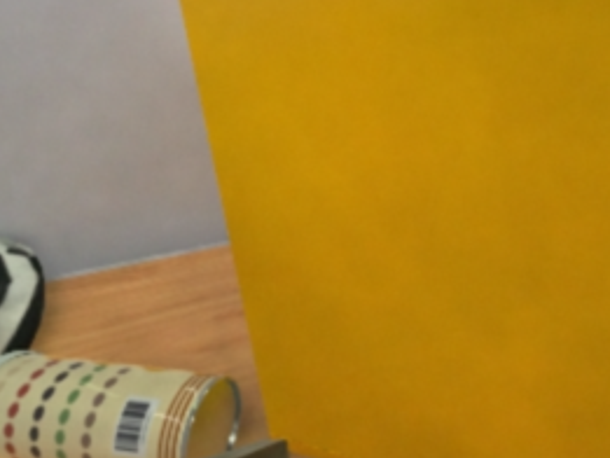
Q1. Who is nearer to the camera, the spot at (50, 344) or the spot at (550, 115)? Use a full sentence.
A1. Weighing the spot at (50, 344) against the spot at (550, 115) for camera distance, the nearer is the spot at (550, 115).

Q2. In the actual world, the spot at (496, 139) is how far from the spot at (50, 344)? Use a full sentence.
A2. The estimated distance from the spot at (50, 344) to the spot at (496, 139) is 431 mm.

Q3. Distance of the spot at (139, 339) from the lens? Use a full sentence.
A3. The spot at (139, 339) is at a depth of 464 mm.

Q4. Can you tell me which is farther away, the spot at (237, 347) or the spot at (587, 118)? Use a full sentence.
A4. Depth comparison of the spot at (237, 347) and the spot at (587, 118): the farther is the spot at (237, 347).

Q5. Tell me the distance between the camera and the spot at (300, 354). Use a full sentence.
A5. Seen from the camera, the spot at (300, 354) lies at a depth of 282 mm.

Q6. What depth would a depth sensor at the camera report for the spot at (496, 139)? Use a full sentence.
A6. From the viewpoint of this photo, the spot at (496, 139) is 172 mm away.

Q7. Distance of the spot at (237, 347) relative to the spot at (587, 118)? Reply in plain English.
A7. Straight-line distance, the spot at (587, 118) to the spot at (237, 347): 349 mm.

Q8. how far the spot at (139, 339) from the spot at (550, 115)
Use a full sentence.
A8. The estimated distance from the spot at (550, 115) to the spot at (139, 339) is 400 mm.

